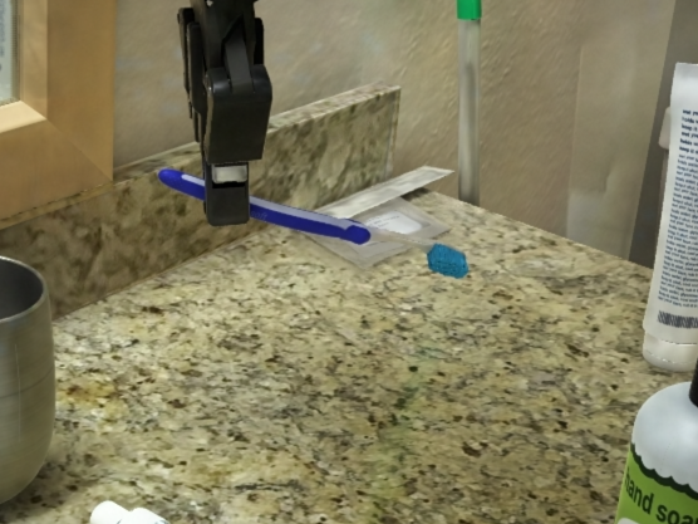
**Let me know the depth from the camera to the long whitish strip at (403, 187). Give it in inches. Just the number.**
44.8

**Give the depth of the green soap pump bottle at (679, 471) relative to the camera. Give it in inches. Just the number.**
24.2

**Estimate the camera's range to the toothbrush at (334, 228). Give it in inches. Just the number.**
30.0

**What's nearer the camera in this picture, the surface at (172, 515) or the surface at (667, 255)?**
surface at (172, 515)

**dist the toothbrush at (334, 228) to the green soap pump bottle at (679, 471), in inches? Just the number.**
9.1

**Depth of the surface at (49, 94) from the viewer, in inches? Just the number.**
33.3

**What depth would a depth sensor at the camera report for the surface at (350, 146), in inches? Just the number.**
43.9

